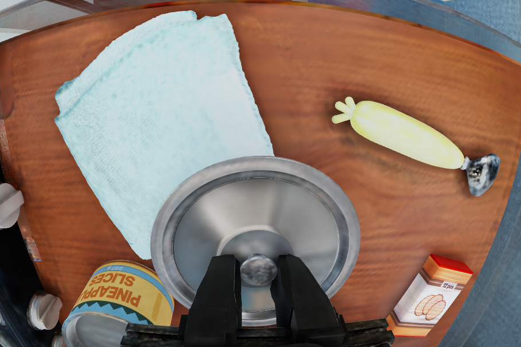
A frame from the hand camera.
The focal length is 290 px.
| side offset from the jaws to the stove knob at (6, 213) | Left by 16 cm |
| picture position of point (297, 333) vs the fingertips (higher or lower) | Lower |
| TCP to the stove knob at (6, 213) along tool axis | 2 cm |
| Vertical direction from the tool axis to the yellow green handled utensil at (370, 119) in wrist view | Up |
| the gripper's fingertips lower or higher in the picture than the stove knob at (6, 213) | Lower |
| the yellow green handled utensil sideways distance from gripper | Right by 6 cm |
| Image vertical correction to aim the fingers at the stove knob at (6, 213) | Up |
